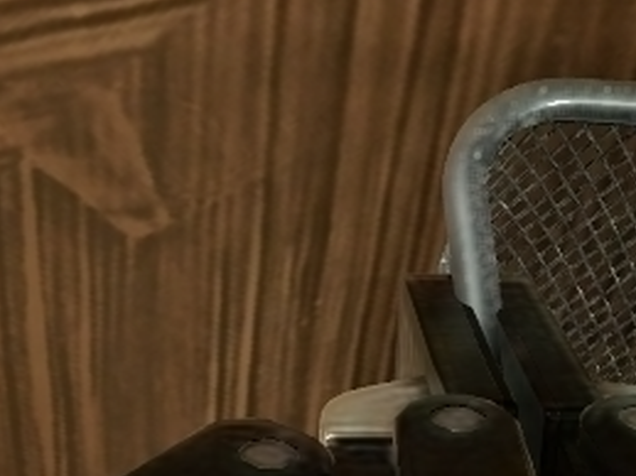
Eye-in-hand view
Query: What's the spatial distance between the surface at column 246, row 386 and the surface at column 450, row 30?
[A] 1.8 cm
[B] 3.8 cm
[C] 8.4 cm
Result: [C] 8.4 cm
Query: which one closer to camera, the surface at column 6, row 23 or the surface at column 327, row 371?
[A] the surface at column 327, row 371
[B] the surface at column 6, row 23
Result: [B] the surface at column 6, row 23
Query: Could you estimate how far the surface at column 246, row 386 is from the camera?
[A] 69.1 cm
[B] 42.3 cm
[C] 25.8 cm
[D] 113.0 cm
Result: [C] 25.8 cm
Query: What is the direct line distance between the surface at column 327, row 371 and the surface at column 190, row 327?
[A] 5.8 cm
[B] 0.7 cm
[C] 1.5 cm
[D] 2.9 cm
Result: [D] 2.9 cm
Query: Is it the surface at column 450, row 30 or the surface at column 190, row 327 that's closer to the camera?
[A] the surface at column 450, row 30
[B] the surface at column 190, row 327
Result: [A] the surface at column 450, row 30
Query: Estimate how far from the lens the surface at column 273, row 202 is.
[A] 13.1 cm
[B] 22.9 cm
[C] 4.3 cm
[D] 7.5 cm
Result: [B] 22.9 cm
